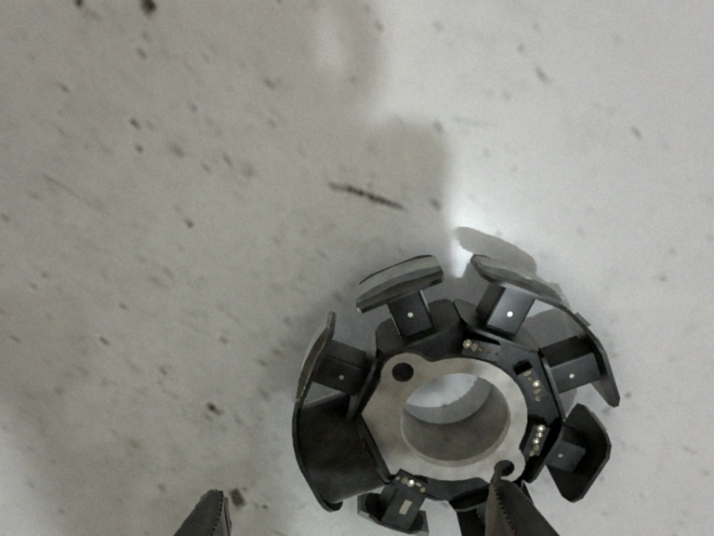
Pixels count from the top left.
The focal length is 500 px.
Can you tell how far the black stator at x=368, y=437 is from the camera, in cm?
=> 13.5 cm
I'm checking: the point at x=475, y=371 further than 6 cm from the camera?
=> yes
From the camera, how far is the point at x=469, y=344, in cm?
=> 12.4 cm
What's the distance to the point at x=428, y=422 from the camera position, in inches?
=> 6.2 in
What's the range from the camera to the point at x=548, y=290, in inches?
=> 4.9 in
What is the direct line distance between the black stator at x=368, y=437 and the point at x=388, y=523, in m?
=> 0.032 m
